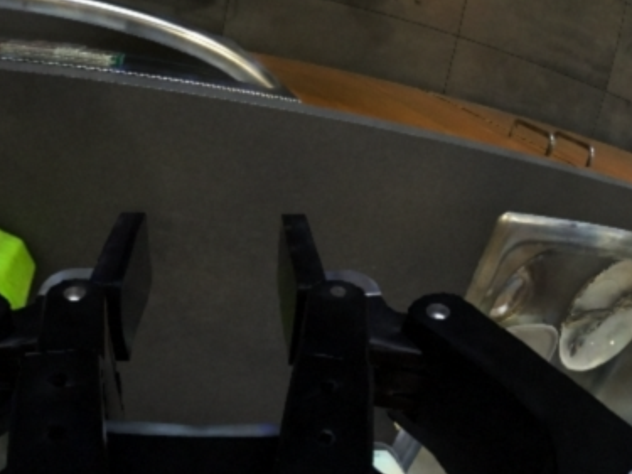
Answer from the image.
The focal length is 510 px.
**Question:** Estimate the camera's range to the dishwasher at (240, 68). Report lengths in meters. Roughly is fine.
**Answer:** That's 0.41 meters.

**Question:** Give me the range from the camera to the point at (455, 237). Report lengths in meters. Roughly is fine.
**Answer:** It's roughly 0.45 meters from the lens.

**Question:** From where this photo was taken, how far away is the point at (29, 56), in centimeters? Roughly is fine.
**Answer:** Estimated at 34 centimeters.

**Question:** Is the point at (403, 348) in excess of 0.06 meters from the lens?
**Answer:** yes

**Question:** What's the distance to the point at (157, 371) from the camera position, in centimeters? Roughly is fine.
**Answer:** It's 44 centimeters away.

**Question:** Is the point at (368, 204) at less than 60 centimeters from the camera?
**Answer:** yes

